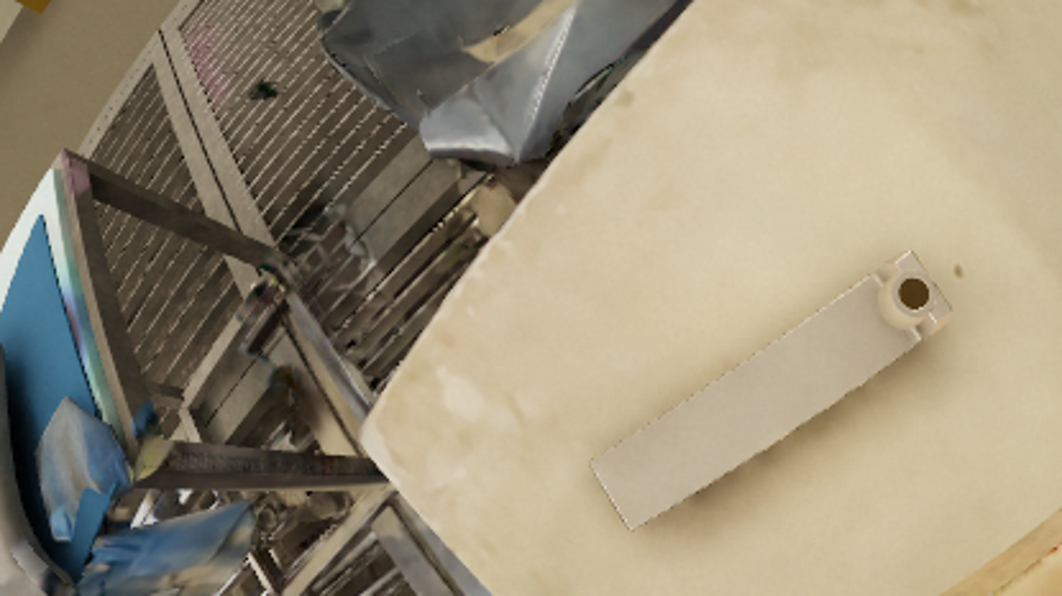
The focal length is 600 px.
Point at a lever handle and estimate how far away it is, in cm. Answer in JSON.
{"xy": [817, 379], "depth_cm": 17.8}
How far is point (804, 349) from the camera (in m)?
0.18
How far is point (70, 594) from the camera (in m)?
0.25
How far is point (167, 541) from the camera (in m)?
0.35
